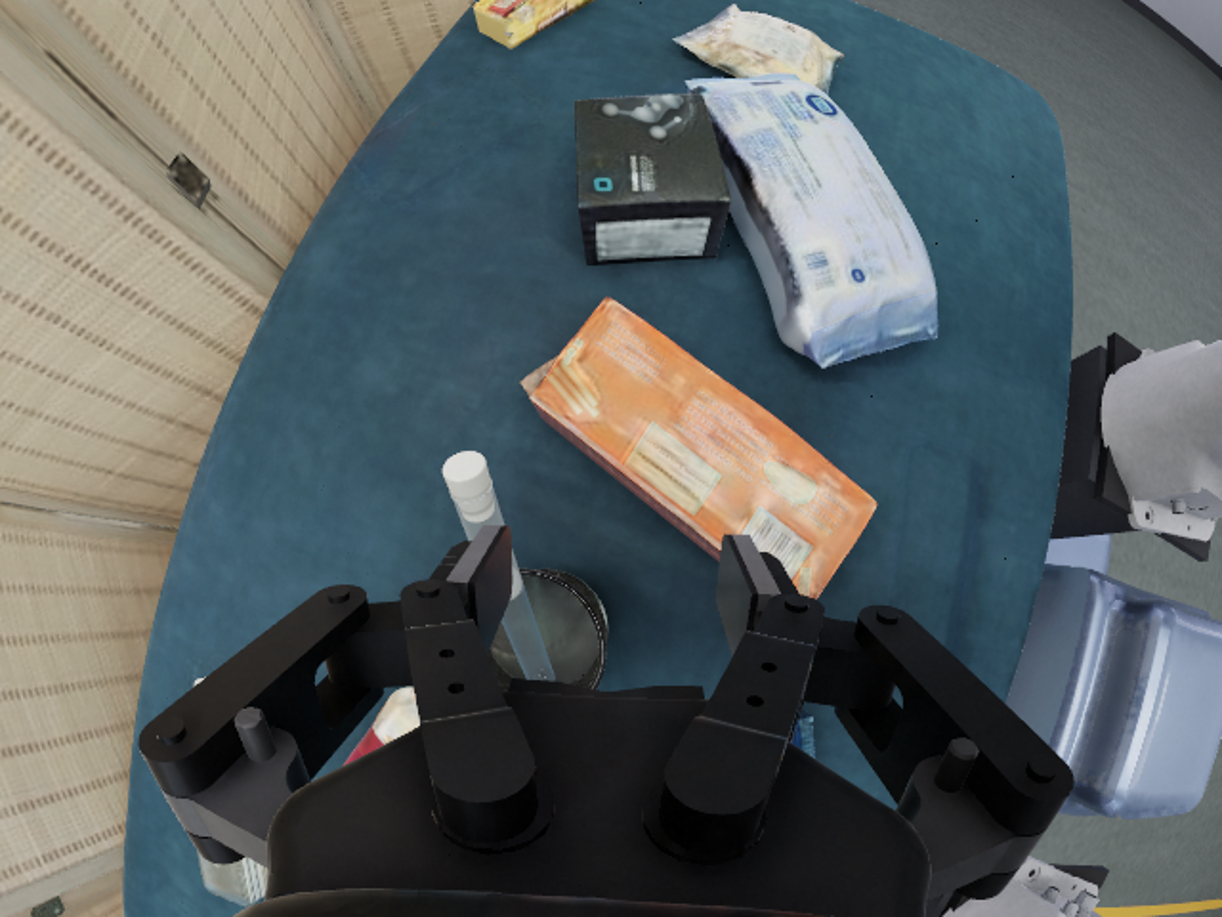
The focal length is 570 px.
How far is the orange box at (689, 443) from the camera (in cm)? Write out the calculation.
Actual span ≈ 22.0 cm
Opposite edges: (567, 345), (839, 563)
Span in pixels = √((839 − 567)² + (563 − 345)²) = 349 px
Depth = focal length × actual span / span in pixels = 570 × 22.0 / 349 = 35.9 cm
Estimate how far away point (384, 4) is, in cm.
62.0
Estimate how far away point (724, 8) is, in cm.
47.7
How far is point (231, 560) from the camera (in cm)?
38.9
